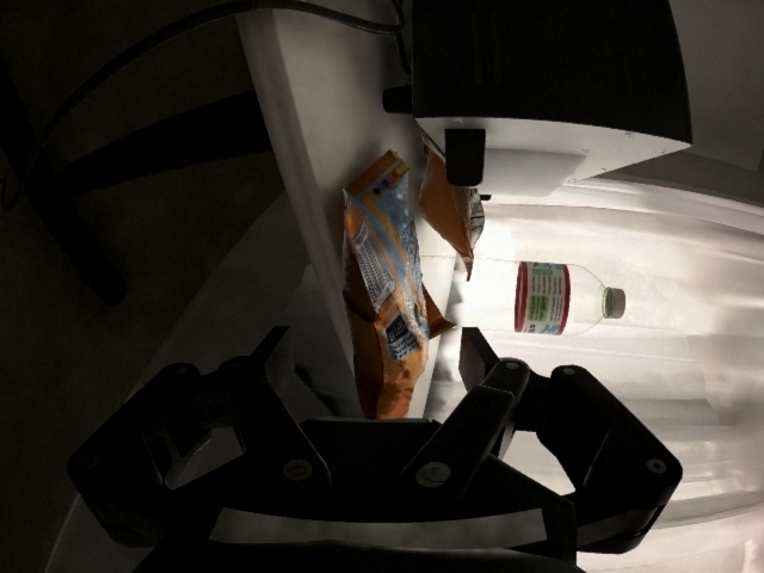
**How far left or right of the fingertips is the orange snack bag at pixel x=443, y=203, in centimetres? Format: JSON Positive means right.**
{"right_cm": 5.6}

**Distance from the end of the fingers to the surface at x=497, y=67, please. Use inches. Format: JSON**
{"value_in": 6.5}

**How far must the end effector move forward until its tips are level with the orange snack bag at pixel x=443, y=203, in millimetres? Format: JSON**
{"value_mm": 152}

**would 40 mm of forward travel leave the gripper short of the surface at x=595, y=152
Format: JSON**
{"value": true}

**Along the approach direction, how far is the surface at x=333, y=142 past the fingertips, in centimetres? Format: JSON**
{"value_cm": 1.1}

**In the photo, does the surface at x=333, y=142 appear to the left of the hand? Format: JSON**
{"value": true}

